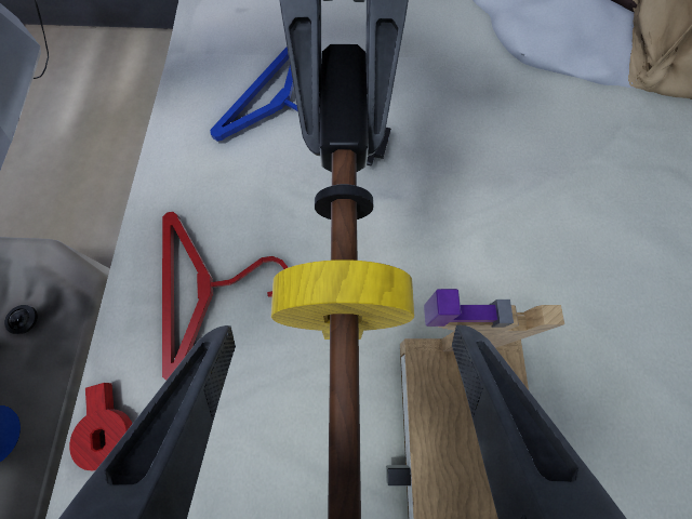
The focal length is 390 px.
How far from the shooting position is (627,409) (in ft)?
1.25

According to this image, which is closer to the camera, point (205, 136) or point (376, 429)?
point (376, 429)

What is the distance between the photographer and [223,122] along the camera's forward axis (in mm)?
487

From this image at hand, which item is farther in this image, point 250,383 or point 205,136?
point 205,136

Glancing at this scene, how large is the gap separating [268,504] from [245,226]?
28.5 centimetres

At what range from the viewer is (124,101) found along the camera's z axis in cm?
103.0

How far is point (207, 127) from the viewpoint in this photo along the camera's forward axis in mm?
506

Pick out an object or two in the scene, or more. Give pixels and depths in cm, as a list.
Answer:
- yellow disc [304,302]: 12.2 cm
- red hanger [168,318]: 40.5 cm
- blue hanger [226,125]: 48.5 cm

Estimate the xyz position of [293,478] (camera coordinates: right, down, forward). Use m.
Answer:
(-0.049, 0.206, 0.367)

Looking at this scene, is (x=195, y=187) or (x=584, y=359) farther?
(x=195, y=187)

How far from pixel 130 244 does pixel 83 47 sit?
39.15 inches

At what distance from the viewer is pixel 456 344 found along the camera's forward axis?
0.12 m

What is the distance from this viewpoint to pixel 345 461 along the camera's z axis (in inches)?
4.70

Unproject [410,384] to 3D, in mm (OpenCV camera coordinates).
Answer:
(59, 114, 355)

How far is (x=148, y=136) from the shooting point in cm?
50.7

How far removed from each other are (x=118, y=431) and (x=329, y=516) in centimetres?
33.4

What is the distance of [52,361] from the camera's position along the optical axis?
1.779 feet

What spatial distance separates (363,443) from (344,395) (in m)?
0.28
